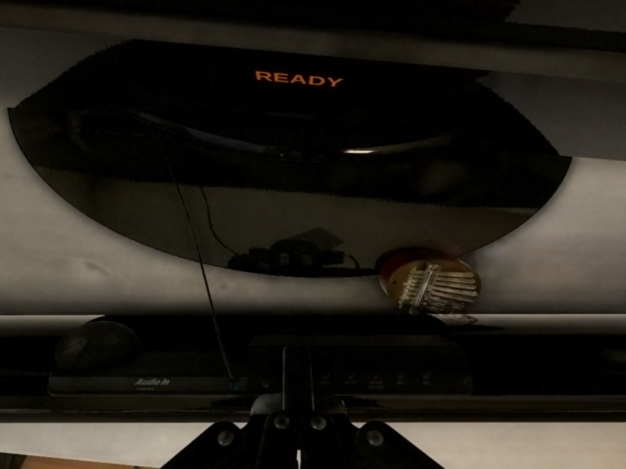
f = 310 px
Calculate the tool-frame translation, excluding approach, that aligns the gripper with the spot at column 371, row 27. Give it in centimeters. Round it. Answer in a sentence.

To center the spot at column 371, row 27 on the tool axis, the gripper moves 2 centimeters to the right and 14 centimeters up.

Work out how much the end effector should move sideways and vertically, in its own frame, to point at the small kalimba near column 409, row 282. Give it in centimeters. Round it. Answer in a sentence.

Move 8 centimeters to the right and 1 centimeter up.

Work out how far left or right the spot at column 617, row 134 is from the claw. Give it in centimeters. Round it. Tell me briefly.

Best guess: 16 centimeters to the right.

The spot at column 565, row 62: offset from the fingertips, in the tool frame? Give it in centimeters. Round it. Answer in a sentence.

The fingertips will meet the spot at column 565, row 62 after a gripper-frame move of 9 centimeters to the right, 13 centimeters up and 1 centimeter forward.

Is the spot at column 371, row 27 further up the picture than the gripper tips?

Yes.

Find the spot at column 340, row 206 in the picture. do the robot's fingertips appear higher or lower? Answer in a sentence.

The robot's fingertips are lower in the picture.

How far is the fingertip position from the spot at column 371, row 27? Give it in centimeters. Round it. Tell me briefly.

Looks like 14 centimeters.

